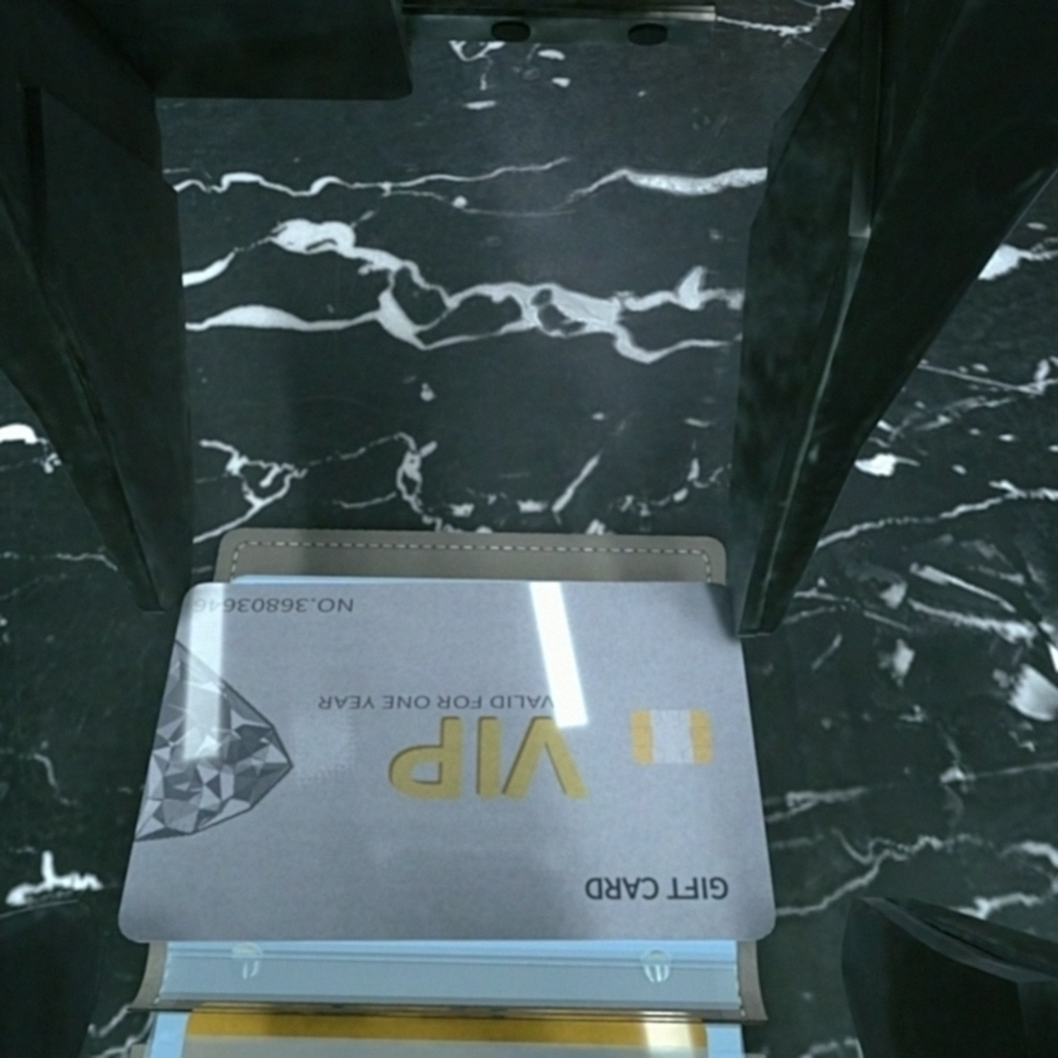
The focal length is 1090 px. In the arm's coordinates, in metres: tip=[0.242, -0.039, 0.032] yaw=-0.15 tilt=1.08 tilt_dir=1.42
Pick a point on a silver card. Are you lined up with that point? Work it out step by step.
Silver card: pixel (355, 769)
Where the gripper would land if it went straight down: (492, 905)
Error right in the image ≈ -0.020 m
Error up in the image ≈ 0.018 m
Image right, in the arm's axes = (cos(yaw), sin(yaw)) = (cos(-0.15), sin(-0.15)) = (0.989, -0.149)
Image up, in the arm's axes = (-sin(yaw), cos(yaw)) = (0.149, 0.989)
Move = error right * image right + error up * image up = -0.020 * (0.989, -0.149) + 0.018 * (0.149, 0.989) = (-0.017, 0.021) m
Goal = tip + move = (0.242, -0.039) + (-0.017, 0.021) = (0.225, -0.018) m
Distance to move = sqrt((-0.017)^2 + 0.021^2) = 0.027 m
Lined up (within 0.02 m)? 0.027 >= 0.02, so no
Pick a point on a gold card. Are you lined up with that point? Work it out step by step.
Gold card: pixel (641, 1033)
Where the gripper would land if it went straight down: (492, 905)
Error right in the image ≈ 0.023 m
Error up in the image ≈ -0.012 m
Image right, in the arm's axes = (cos(yaw), sin(yaw)) = (cos(-0.15), sin(-0.15)) = (0.989, -0.149)
Image up, in the arm's axes = (-sin(yaw), cos(yaw)) = (0.149, 0.989)
Move = error right * image right + error up * image up = 0.023 * (0.989, -0.149) + (-0.012) * (0.149, 0.989) = (0.021, -0.015) m
Goal = tip + move = (0.242, -0.039) + (0.021, -0.015) = (0.263, -0.054) m
Distance to move = sqrt(0.021^2 + (-0.015)^2) = 0.026 m
Lined up (within 0.02 m)? 0.026 >= 0.02, so no
